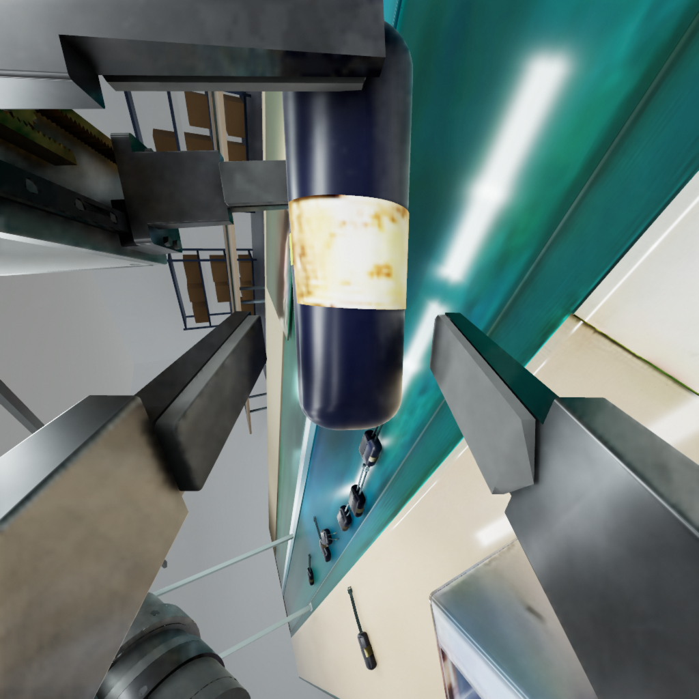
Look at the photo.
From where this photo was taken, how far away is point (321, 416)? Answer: 0.065 metres
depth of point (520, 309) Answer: 0.311 metres
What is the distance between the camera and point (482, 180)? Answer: 0.338 metres
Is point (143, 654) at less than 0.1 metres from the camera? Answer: No
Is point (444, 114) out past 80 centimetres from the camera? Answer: No
